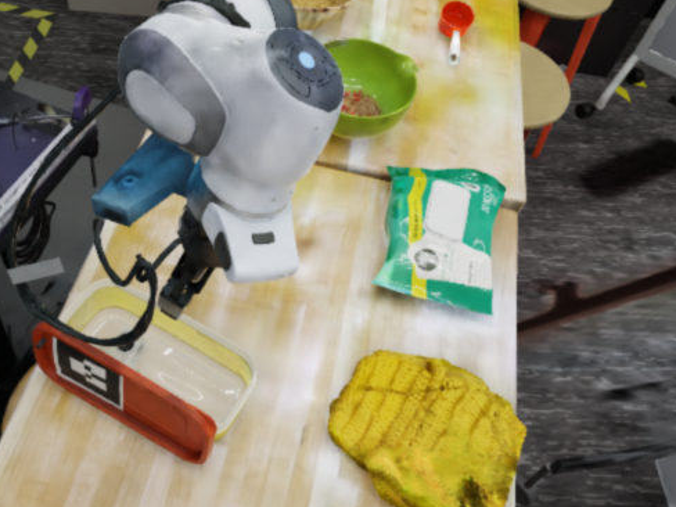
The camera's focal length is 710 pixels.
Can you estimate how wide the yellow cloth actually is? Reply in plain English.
I'd put it at 21.6 centimetres.
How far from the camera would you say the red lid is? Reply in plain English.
Close to 79.6 centimetres.
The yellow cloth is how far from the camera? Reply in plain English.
I'd say 81.7 centimetres.
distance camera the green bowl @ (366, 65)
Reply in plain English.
Depth: 119.7 centimetres.
